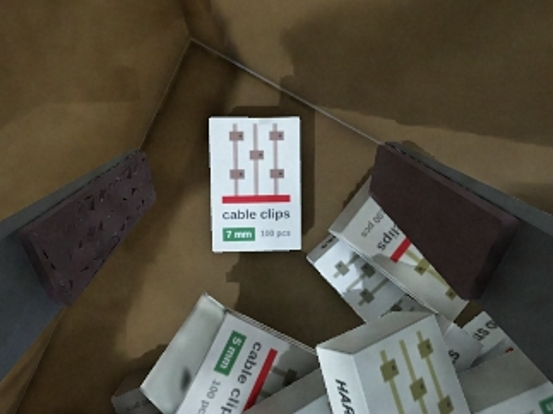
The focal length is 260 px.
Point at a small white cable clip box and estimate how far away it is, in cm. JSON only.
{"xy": [250, 187], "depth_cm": 17.8}
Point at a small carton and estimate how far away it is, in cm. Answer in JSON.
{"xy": [392, 396], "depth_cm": 11.1}
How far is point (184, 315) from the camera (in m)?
0.206
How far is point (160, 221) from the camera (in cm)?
20.2
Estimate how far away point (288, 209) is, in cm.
18.0
